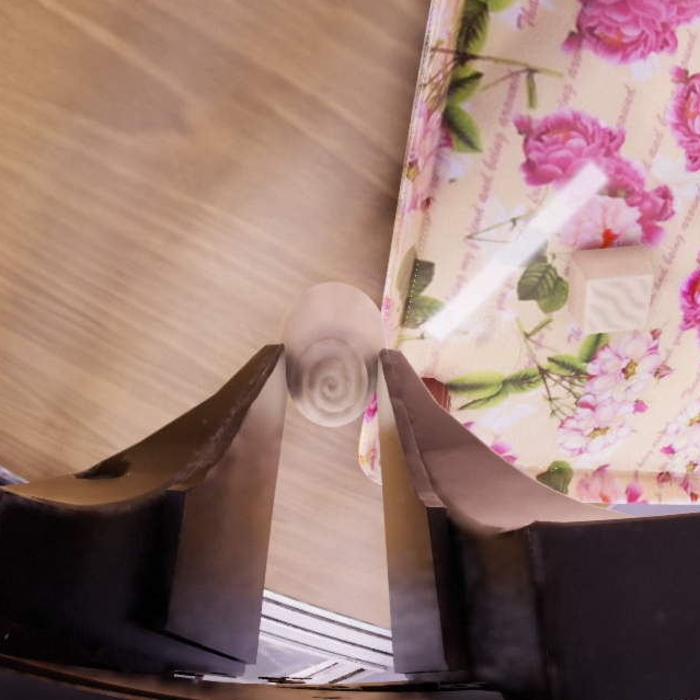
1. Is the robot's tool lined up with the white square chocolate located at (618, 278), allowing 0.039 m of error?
No
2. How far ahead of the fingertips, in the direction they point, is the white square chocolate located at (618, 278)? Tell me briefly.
Roughly 0.039 m.
